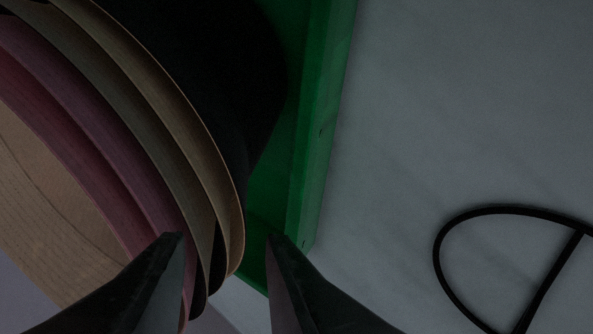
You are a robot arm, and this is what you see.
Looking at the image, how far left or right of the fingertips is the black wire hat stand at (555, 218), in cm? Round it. right 19 centimetres
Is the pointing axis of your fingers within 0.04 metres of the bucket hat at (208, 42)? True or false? false
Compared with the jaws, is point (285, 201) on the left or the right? right
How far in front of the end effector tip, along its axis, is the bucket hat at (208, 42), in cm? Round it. 18 centimetres
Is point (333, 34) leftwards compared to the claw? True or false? false
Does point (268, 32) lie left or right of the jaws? right
